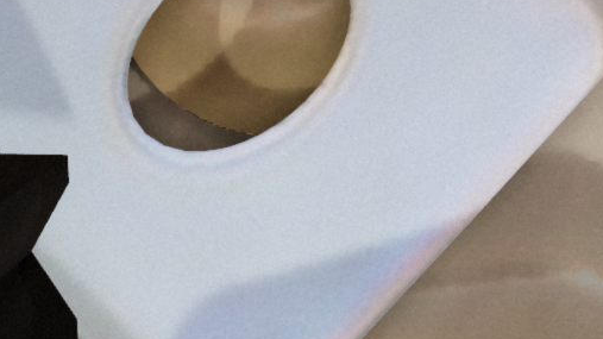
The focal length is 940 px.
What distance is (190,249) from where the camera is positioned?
0.618 ft

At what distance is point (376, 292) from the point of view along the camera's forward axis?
0.622 feet

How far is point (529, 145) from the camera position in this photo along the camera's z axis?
0.196m

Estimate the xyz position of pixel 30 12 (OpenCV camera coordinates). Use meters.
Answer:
(-0.057, -0.033, 0.201)

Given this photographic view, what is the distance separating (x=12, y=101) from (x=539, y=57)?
0.111m

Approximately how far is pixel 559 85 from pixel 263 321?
0.080 meters

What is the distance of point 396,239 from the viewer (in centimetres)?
19.0

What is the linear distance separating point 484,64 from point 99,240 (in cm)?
8.7

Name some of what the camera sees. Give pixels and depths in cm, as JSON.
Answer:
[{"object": "white box lid", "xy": [37, 4], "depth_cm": 20.1}]

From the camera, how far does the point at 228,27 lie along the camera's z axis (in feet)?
0.715

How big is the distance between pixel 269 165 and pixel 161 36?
0.161 ft

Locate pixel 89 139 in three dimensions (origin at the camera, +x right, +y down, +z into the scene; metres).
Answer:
(-0.043, -0.006, 0.193)

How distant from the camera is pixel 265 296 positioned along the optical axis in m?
0.188

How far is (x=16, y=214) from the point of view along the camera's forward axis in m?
0.086

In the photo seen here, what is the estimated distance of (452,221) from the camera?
192mm
